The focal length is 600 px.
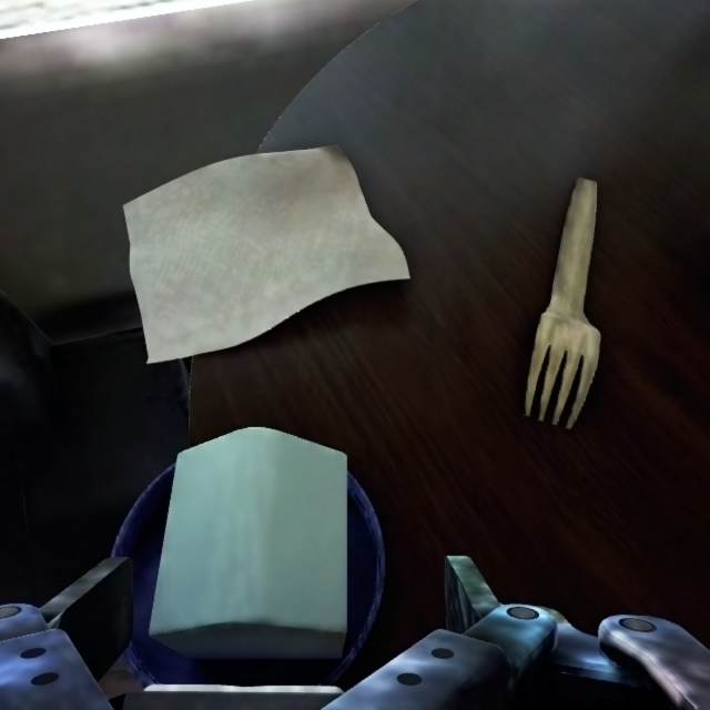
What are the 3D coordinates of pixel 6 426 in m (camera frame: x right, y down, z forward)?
(-0.449, 0.092, 0.778)

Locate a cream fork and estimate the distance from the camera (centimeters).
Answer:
(568, 331), 26.2 centimeters

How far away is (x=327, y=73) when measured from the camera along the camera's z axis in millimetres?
376

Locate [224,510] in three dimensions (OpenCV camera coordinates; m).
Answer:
(-0.034, 0.040, 0.156)

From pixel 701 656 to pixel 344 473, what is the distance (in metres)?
0.103

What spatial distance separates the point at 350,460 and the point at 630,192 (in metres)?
0.217

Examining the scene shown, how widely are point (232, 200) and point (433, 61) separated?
17.3 cm

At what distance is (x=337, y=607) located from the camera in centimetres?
15.7

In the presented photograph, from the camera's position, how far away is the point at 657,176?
334 mm

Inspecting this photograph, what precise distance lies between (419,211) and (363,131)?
69 millimetres

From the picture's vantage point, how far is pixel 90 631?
128 mm

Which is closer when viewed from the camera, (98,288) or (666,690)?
(666,690)

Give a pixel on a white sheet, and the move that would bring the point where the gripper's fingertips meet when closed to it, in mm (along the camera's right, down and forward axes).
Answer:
(279, 244), offset (-21, -116, 132)

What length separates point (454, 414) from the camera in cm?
25.4

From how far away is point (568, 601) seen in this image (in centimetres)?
21.6

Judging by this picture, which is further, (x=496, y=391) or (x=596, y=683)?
(x=496, y=391)

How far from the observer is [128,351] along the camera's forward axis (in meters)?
0.852

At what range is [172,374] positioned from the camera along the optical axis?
85.0 centimetres

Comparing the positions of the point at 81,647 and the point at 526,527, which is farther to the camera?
the point at 526,527
